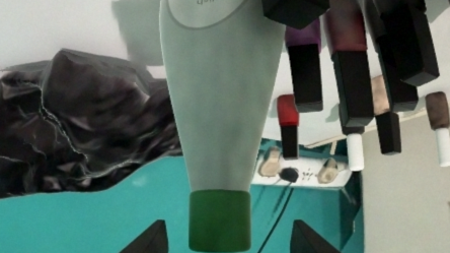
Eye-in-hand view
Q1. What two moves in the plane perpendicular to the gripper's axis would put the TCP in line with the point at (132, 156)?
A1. left by 0.08 meters, down by 0.05 meters

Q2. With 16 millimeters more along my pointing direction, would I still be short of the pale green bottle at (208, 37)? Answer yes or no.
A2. yes

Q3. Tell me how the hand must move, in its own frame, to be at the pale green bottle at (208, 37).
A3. left by 0.01 meters, up by 0.06 meters, forward by 0.04 meters

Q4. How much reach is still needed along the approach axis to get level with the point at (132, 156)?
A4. 0.15 meters

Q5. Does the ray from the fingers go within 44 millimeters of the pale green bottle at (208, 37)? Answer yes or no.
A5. no

